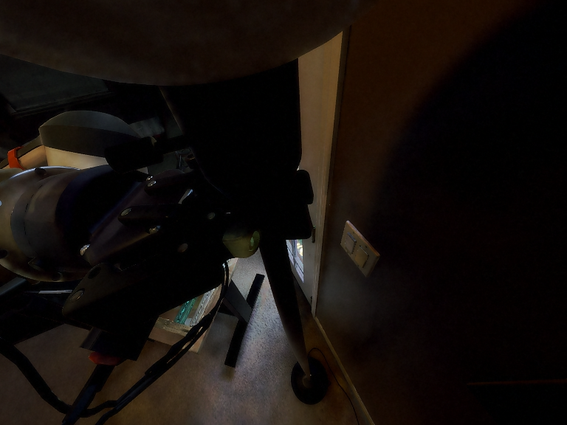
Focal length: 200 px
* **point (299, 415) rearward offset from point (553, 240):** 100.1 cm
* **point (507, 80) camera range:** 17.8 cm
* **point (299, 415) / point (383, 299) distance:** 118.9 cm
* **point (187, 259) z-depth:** 8.4 cm
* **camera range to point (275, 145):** 6.9 cm
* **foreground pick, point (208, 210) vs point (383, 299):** point (208, 210)
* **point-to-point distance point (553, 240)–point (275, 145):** 28.5 cm
